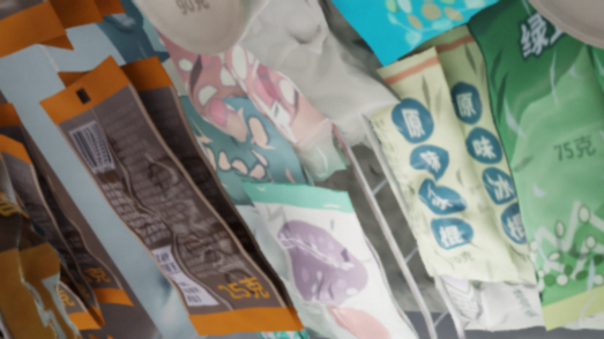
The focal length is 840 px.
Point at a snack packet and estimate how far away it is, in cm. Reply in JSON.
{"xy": [188, 227], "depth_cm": 30.2}
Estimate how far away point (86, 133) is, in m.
0.318
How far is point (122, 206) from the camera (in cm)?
33.1
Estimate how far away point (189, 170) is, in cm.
29.5
